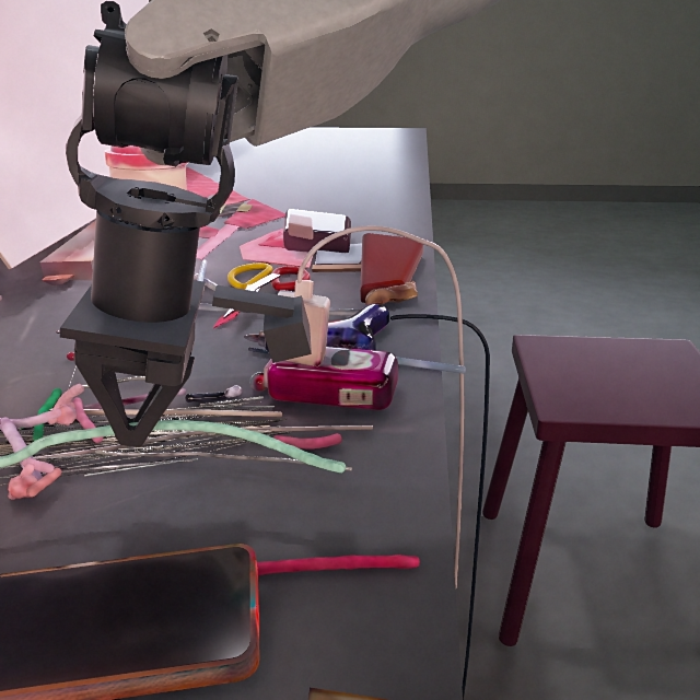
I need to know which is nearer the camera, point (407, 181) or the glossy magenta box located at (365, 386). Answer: The glossy magenta box located at (365, 386).
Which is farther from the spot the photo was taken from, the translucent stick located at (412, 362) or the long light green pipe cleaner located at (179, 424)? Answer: The translucent stick.
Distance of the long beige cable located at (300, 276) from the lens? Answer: Approx. 57.4 cm.
